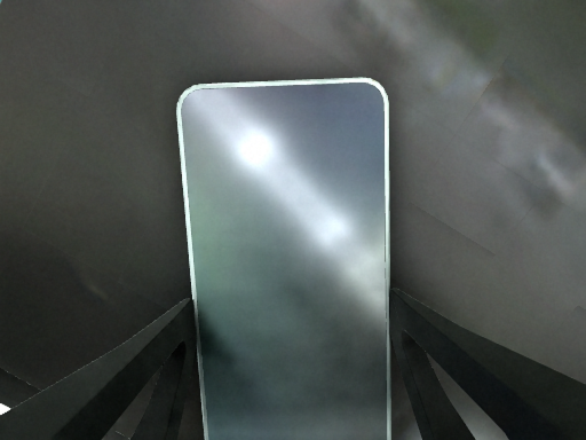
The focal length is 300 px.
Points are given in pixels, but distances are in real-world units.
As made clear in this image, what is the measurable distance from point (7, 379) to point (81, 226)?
0.086 m

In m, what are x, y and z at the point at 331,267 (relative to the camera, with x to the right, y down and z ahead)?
(0.014, 0.017, 0.108)

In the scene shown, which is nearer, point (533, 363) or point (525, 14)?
point (533, 363)

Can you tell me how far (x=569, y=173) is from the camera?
119 mm

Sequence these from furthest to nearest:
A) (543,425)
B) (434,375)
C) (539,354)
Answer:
(539,354), (434,375), (543,425)

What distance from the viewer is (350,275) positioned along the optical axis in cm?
10.8

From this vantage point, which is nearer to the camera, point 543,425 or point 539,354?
point 543,425

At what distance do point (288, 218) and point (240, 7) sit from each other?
0.082 m

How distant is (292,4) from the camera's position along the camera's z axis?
0.368 ft

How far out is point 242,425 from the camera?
11.4 cm

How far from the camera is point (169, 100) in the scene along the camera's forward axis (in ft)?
0.387

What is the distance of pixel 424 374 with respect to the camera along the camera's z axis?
0.307 feet

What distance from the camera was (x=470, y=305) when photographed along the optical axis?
0.428ft

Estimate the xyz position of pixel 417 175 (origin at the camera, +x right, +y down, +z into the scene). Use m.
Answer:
(0.051, -0.018, 0.122)

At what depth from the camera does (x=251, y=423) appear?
4.50 inches

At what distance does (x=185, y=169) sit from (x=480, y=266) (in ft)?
0.410

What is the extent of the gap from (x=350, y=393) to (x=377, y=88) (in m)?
0.111

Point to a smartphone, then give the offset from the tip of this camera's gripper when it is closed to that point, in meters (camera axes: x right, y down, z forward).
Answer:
(266, 320), offset (-0.010, 0.004, -0.004)
